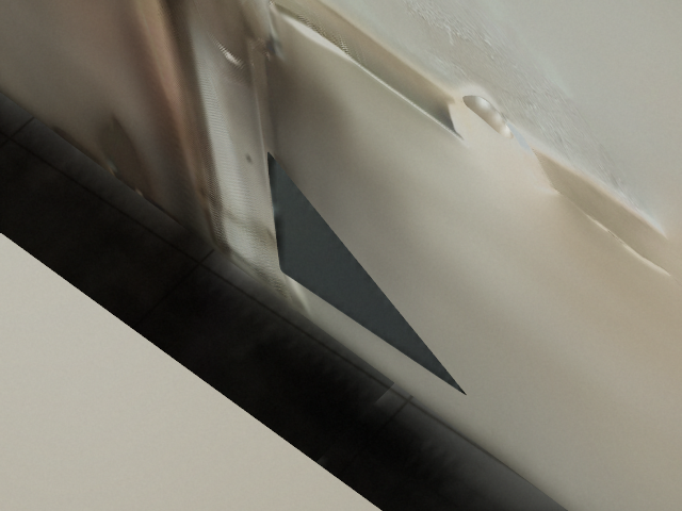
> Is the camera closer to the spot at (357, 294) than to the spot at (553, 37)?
No.
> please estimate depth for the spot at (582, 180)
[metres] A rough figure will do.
2.7 metres.
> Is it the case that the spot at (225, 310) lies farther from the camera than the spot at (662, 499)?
Yes.
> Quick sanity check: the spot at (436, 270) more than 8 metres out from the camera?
No.
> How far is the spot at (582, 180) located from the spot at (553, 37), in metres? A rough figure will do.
0.2 metres.
